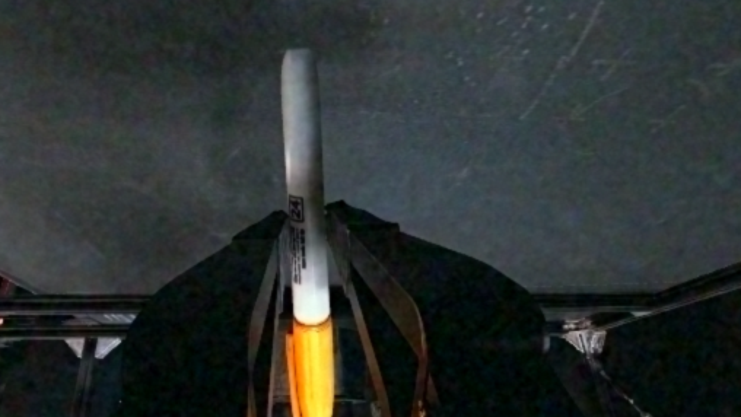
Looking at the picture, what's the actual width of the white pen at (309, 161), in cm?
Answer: 1.1 centimetres
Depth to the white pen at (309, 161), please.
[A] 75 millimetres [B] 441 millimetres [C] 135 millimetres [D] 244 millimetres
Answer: C
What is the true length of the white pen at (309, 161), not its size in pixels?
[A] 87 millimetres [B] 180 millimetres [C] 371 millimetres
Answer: A
